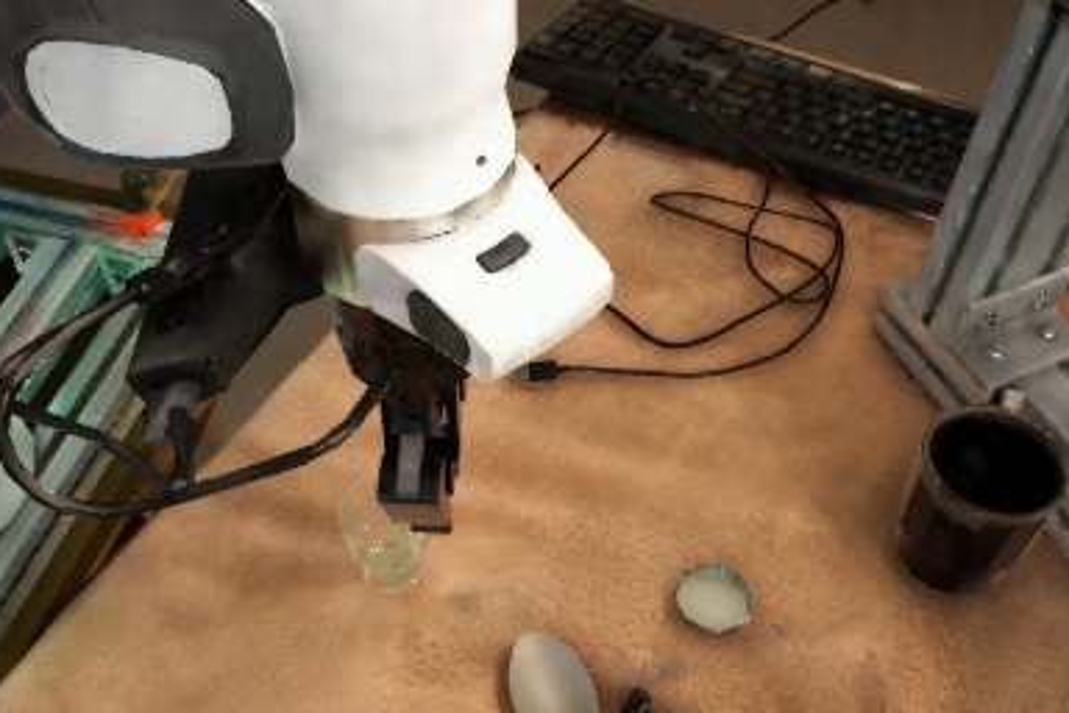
> How broad is the black mug at pixel (998, 505)? Report lengths in inches. Use a full sentence.
Width-wise, the black mug at pixel (998, 505) comes in at 2.9 inches.
> Which sits in front relative to the camera, the metal spoon at pixel (555, 669) or the usb cable at pixel (547, 371)? Use a full sentence.
Comparing the metal spoon at pixel (555, 669) with the usb cable at pixel (547, 371), the nearer to the camera is the metal spoon.
> Width across the metal jar lid at pixel (705, 586), please. Report lengths in inches. Tell me briefly.
The metal jar lid at pixel (705, 586) measures 1.7 inches across.
> Quick check: how far is the small clear cup at pixel (396, 566) from the black mug at pixel (998, 505)? Report lengths in inches. Use a full sentence.
The direct distance between the small clear cup at pixel (396, 566) and the black mug at pixel (998, 505) works out to 13.4 inches.
